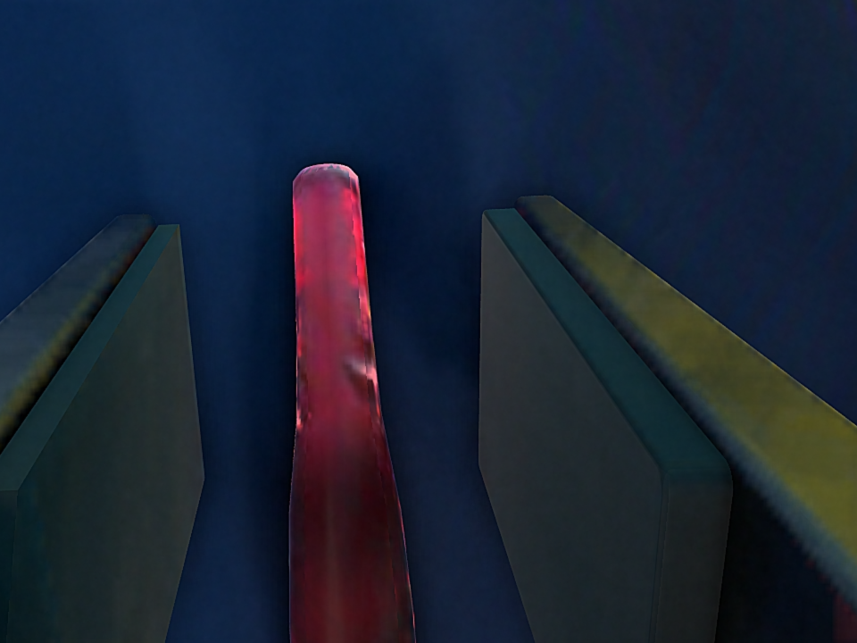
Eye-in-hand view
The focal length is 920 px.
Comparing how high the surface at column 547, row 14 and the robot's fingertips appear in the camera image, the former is higher.
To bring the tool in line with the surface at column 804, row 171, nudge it right.
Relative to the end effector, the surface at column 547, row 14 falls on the right.
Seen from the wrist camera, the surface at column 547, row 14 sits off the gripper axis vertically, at 32 mm up.
